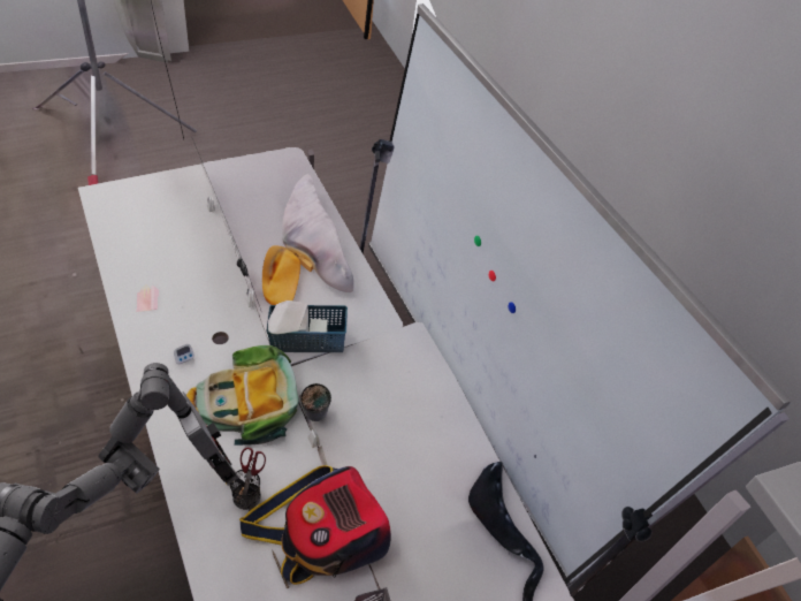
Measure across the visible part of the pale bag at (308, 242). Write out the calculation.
Physical size ≈ 20.5 cm
Edge pixels: (291, 251), (337, 229)
Apparent size = √((337 − 291)² + (251 − 229)²) = 51 px
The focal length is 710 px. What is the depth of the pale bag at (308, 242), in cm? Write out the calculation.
Distance from the camera = focal length × physical size / apparent size = 710 × 20.5 / 51 = 285.4 cm
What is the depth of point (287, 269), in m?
2.792
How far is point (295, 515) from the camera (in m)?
2.071
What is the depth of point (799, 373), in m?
2.495
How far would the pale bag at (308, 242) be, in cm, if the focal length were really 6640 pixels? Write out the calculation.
Distance from the camera = focal length × physical size / apparent size = 6640 × 20.5 / 51 = 2669.0 cm
